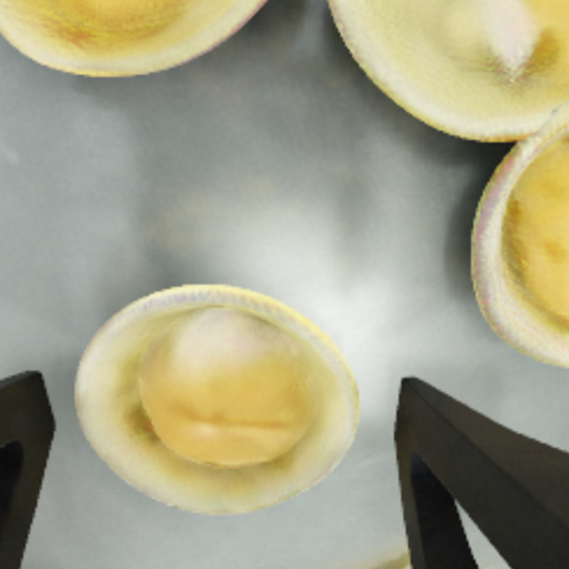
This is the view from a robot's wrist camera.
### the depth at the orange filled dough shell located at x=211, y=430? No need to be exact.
10 cm, roughly.

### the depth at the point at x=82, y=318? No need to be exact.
12 cm, roughly.

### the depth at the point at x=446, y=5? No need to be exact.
8 cm, roughly.

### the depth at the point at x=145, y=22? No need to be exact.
8 cm, roughly.

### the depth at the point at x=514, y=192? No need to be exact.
10 cm, roughly.

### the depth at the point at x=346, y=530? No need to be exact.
14 cm, roughly.

